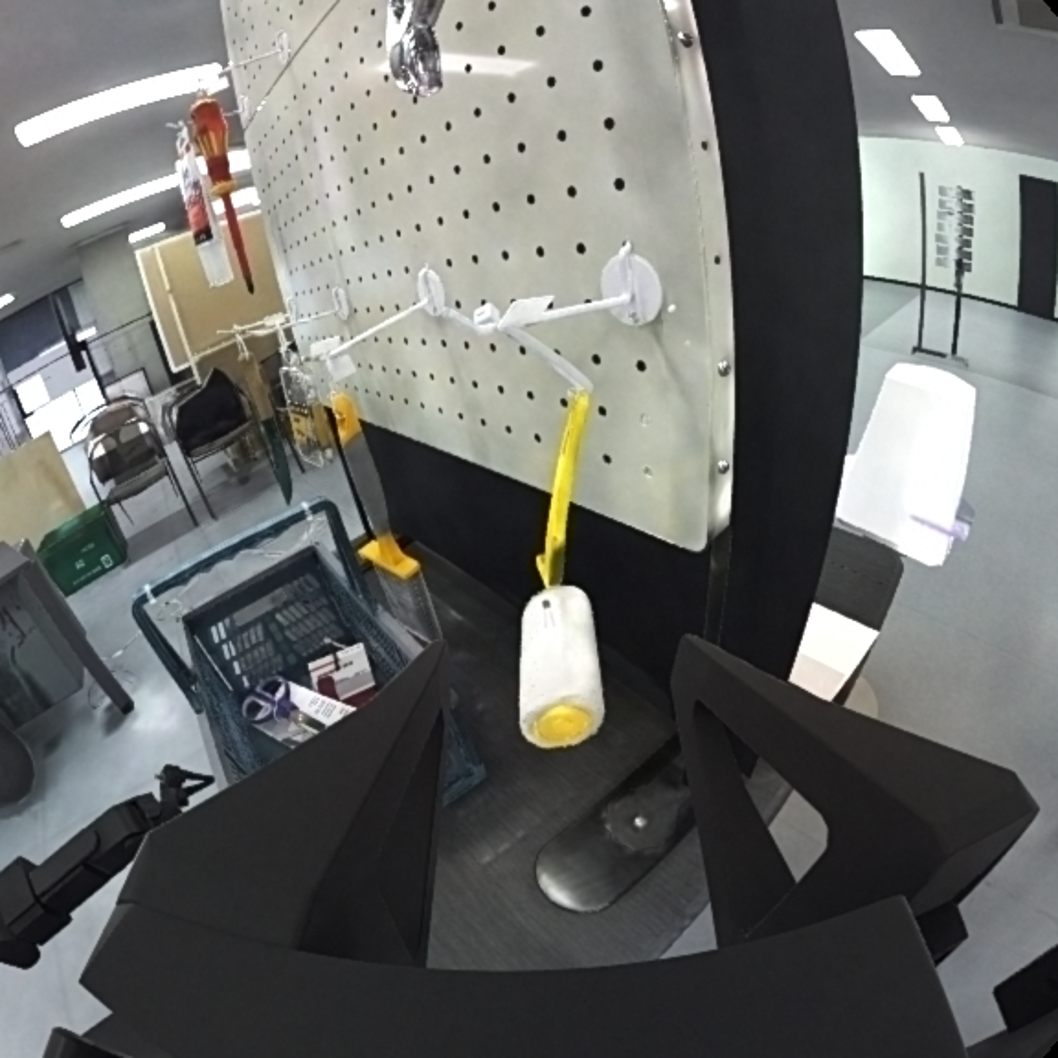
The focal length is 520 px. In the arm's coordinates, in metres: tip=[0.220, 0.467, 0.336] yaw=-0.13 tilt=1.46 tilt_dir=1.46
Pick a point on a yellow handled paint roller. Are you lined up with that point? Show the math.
Yellow handled paint roller: pixel (557, 654)
Going straight down, the gripper lands at: (602, 954)
Offset right in the image ≈ -0.005 m
Offset up in the image ≈ 0.091 m
Image right, in the arm's axes = (cos(yaw), sin(yaw)) = (cos(-0.13), sin(-0.13)) = (0.992, -0.130)
Image up, in the arm's axes = (-sin(yaw), cos(yaw)) = (0.130, 0.992)
Move = offset right * image right + offset up * image up = -0.005 * (0.992, -0.130) + 0.091 * (0.130, 0.992) = (0.007, 0.091) m
New position = tip + move = (0.220, 0.467) + (0.007, 0.091) = (0.227, 0.558) m
Distance to move = sqrt(0.007^2 + 0.091^2) = 0.091 m
Lined up (within 0.02 m)? 0.091 >= 0.02, so no
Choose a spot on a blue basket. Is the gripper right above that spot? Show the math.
Blue basket: pixel (230, 755)
Going straight down, the gripper lands at: (602, 954)
Offset right in the image ≈ -0.297 m
Offset up in the image ≈ 0.138 m
Image right, in the arm's axes = (cos(yaw), sin(yaw)) = (cos(-0.13), sin(-0.13)) = (0.992, -0.130)
Image up, in the arm's axes = (-sin(yaw), cos(yaw)) = (0.130, 0.992)
Move = offset right * image right + offset up * image up = -0.297 * (0.992, -0.130) + 0.138 * (0.130, 0.992) = (-0.277, 0.176) m
New position = tip + move = (0.220, 0.467) + (-0.277, 0.176) = (-0.057, 0.643) m
Distance to move = sqrt((-0.277)^2 + 0.176^2) = 0.328 m
Lined up (within 0.02 m)? 0.328 >= 0.02, so no
